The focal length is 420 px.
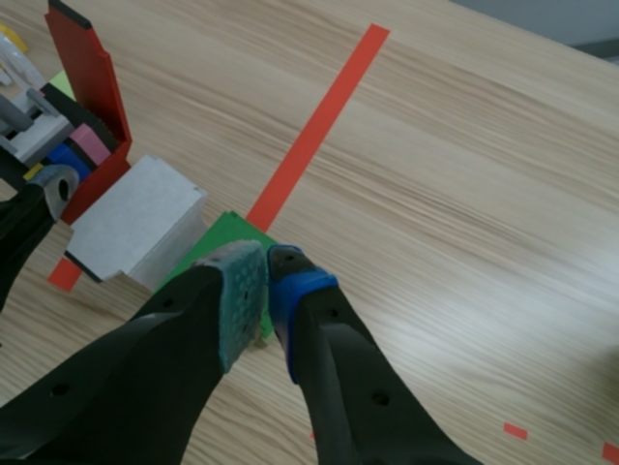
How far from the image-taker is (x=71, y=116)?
238mm

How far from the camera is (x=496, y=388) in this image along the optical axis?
0.932 ft

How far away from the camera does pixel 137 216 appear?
24.2 centimetres

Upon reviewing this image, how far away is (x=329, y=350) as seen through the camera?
0.066 metres

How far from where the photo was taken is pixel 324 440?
75mm

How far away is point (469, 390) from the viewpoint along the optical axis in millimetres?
283

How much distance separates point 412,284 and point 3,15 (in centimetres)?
44.6

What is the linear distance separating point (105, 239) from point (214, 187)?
0.371 feet

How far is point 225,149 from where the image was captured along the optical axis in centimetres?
34.7

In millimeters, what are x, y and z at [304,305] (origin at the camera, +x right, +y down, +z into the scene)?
(-1, 15, 84)

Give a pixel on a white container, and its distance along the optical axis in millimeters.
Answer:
(160, 198), 246 millimeters

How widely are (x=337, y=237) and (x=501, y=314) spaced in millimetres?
131

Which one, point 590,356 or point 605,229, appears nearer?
point 590,356

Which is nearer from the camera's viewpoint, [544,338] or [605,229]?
[544,338]

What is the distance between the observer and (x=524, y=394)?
283mm

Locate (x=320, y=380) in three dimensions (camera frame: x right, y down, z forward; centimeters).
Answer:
(0.2, 2.7, 7.7)

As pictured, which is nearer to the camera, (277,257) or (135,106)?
(277,257)

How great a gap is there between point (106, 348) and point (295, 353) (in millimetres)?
43
